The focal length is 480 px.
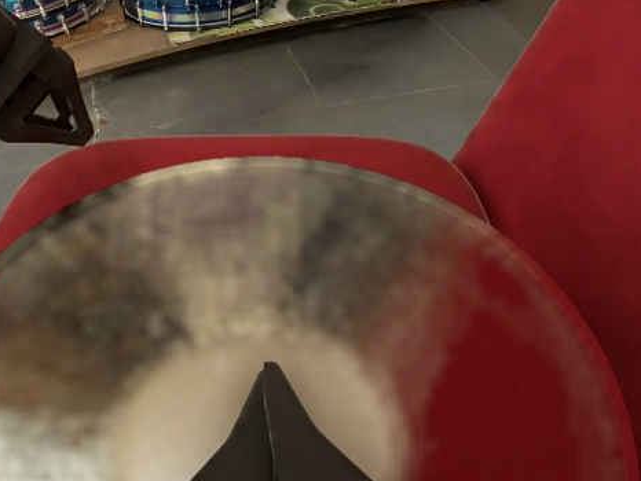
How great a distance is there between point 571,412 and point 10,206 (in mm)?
419

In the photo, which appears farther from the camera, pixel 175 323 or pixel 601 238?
pixel 601 238

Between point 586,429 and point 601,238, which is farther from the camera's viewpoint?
point 601,238

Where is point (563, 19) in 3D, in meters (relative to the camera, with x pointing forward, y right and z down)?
(0.309, 0.194, -0.162)

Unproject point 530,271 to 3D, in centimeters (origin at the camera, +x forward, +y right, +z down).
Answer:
(22.3, 10.5, 1.7)

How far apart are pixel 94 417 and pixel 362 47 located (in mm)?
1376

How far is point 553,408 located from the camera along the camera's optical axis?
0.518ft

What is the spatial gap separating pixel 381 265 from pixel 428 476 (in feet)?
0.264

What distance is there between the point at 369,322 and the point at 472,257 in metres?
0.086

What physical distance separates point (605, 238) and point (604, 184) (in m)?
0.035

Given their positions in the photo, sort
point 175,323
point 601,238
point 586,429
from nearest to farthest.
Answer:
1. point 175,323
2. point 586,429
3. point 601,238

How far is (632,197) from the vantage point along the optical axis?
0.835 feet

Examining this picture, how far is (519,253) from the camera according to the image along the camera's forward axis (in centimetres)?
23.0

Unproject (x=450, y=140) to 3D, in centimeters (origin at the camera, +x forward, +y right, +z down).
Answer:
(110.3, 31.7, -23.3)

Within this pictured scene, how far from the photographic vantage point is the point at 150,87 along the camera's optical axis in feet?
3.732

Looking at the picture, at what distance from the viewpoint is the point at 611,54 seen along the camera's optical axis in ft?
0.883

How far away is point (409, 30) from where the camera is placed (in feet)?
4.657

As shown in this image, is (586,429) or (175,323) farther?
(586,429)

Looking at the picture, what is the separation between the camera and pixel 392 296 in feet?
0.522

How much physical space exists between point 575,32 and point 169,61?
1.159 m

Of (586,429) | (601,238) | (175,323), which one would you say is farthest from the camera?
(601,238)

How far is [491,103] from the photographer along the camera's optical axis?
1.326 ft

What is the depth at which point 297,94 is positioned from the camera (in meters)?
1.160
